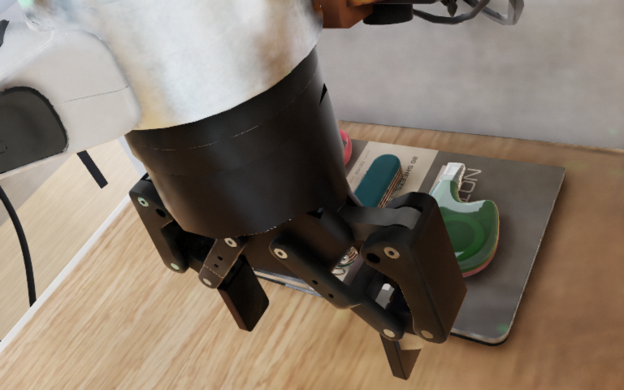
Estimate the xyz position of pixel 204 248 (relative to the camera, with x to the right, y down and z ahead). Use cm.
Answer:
(-5.5, 2.7, 32.2)

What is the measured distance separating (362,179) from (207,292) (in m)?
0.126

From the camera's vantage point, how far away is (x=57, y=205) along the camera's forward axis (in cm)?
180.2

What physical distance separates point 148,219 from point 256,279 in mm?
71

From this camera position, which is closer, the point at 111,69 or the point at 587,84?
the point at 111,69

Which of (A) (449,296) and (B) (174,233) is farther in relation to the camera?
(B) (174,233)

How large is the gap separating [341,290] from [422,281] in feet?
0.128

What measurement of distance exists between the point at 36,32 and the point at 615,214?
0.327 metres

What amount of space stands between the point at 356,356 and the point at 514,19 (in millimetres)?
194

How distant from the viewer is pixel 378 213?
0.236m

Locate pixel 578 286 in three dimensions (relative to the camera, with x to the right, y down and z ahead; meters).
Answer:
(0.146, 0.050, 0.344)

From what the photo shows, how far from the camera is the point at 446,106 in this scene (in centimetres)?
44.6

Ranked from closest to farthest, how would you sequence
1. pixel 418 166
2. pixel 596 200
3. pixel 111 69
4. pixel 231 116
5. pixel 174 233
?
pixel 111 69, pixel 231 116, pixel 174 233, pixel 596 200, pixel 418 166

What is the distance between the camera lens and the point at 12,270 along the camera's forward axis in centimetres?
164.9

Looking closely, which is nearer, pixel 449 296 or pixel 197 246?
pixel 449 296

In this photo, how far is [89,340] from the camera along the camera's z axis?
0.411 metres

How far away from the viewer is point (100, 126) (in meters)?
0.183

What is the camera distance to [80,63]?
6.65 inches

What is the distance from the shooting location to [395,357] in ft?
0.922

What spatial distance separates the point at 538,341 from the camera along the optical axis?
32.8 centimetres

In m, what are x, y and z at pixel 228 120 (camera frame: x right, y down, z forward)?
(-0.025, -0.023, 0.192)

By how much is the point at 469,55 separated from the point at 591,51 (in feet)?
0.240

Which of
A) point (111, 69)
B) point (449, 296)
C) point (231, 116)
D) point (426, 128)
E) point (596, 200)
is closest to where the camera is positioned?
point (111, 69)
